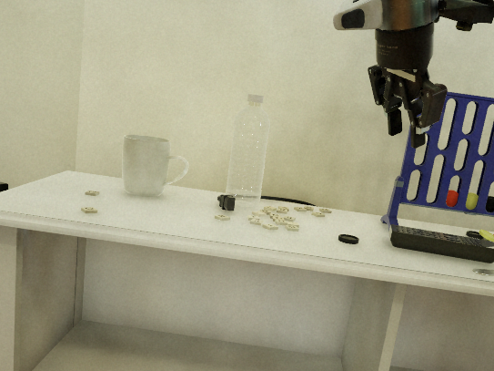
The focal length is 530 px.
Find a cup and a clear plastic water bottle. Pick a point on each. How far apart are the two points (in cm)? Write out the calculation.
Cup: at (142, 151), depth ≈ 89.4 cm
Clear plastic water bottle: at (249, 139), depth ≈ 91.8 cm
Difference in the image plane ≈ 18.2 cm
Depth difference = 91.8 - 89.4 = 2.4 cm
Distance = sqrt(difference in the image plane^2 + depth difference^2) = sqrt(18.2^2 + 2.4^2) = 18.4 cm
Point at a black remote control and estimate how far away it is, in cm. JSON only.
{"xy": [413, 240], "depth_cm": 80.2}
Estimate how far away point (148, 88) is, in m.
1.099
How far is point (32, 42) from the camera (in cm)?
109.9
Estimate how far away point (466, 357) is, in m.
1.099
